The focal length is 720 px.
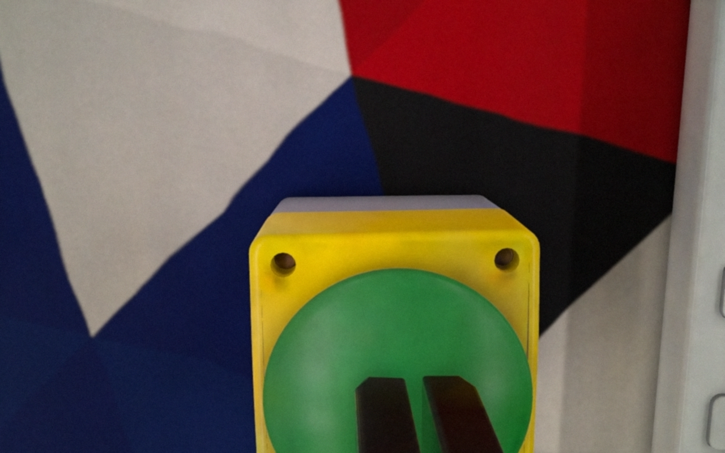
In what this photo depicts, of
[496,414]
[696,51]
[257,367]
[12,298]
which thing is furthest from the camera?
[12,298]

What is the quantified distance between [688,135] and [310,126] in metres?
0.118

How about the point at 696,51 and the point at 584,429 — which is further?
the point at 584,429

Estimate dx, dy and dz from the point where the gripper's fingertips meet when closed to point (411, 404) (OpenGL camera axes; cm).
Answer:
(0.1, -0.1, -2.0)

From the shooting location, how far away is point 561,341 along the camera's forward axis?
0.818ft

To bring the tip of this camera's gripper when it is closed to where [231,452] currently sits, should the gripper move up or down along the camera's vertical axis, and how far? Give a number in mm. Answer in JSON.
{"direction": "down", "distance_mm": 43}

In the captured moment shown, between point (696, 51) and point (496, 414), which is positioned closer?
point (496, 414)

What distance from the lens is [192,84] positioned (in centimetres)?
23.1

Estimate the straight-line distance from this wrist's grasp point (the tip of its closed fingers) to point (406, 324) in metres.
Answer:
0.025

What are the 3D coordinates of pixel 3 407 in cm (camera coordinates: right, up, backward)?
(-12.5, -6.3, -25.1)

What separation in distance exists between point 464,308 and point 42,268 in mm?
156

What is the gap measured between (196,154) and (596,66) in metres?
0.132

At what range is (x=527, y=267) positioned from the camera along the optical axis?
0.574ft

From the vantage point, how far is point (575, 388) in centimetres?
25.2

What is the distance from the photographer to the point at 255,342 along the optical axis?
0.178 metres

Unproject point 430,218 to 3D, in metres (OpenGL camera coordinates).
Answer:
(0.018, 0.002, -0.192)

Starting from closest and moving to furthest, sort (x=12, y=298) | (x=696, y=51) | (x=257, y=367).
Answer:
(x=257, y=367) → (x=696, y=51) → (x=12, y=298)

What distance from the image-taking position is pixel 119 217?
0.240 m

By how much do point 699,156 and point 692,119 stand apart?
0.012m

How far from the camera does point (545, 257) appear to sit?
0.243 metres

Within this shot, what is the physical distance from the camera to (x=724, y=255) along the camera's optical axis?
0.707 feet

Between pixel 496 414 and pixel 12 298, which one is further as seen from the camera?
pixel 12 298

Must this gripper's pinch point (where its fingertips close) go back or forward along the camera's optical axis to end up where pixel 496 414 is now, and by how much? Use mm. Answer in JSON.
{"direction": "forward", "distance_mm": 25}

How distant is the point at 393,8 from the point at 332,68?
0.027 metres

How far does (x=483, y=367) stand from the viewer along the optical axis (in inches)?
6.13

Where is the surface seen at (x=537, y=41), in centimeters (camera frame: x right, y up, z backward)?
(5.6, 5.9, -23.0)

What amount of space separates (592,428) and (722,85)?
0.124m
